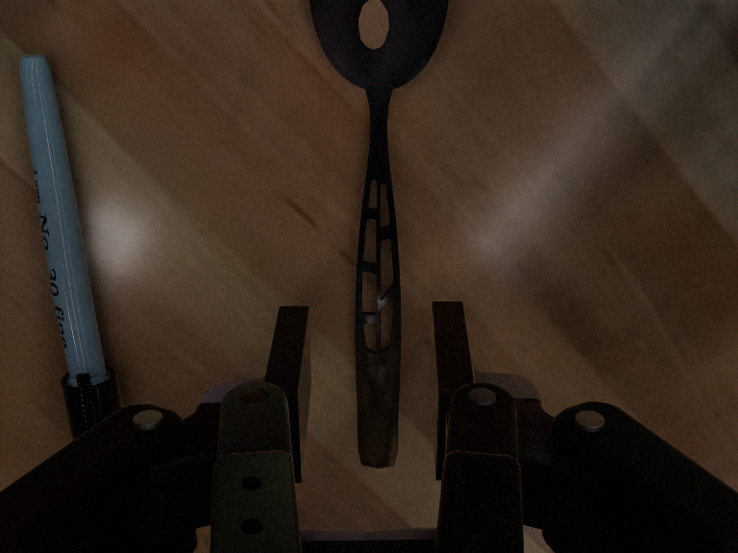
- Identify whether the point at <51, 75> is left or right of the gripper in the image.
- left
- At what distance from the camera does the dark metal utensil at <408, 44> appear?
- 20.8cm
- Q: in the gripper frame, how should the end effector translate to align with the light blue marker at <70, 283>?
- left 8.0cm, then up 0.0cm
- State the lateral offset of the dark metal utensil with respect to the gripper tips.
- right 0.9cm
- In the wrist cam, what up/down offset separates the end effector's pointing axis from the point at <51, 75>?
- up 5.4cm
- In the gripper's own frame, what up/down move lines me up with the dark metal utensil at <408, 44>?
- up 6.1cm
